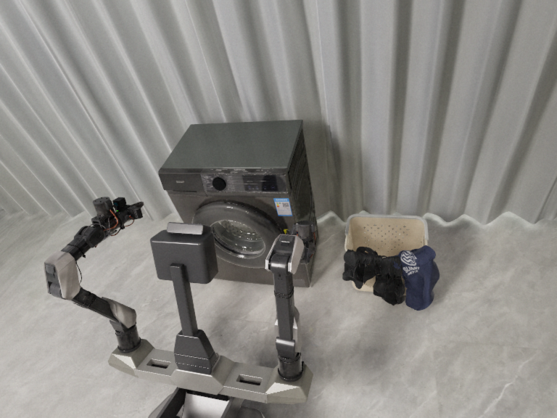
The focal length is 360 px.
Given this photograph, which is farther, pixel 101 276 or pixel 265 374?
pixel 101 276

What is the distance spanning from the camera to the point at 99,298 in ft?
4.182

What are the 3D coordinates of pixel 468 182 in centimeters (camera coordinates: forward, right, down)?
(195.9, 103.8, -14.5)

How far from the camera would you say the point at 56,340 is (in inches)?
81.85

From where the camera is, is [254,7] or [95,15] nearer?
[254,7]

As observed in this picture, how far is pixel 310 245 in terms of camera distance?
52.27 inches

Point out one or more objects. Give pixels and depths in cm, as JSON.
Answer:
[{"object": "washing machine component", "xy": [183, 176], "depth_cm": 156.9}, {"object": "black clothing", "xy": [359, 267], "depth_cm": 171.1}, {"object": "navy blue shirt", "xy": [424, 269], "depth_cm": 162.1}]

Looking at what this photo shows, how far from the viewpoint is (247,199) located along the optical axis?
5.148 feet

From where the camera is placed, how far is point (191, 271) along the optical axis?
1153 mm

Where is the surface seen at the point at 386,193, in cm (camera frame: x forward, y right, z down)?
(205.3, 61.8, -8.9)

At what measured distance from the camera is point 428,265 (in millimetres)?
1616

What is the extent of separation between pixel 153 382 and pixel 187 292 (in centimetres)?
91.8

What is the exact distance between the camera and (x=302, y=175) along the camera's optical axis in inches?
67.81

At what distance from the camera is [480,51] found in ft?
4.812

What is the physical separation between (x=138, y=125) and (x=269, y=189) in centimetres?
104.2

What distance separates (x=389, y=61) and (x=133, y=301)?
192.2cm

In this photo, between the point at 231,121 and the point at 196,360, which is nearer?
the point at 196,360

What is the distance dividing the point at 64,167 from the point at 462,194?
2564 millimetres
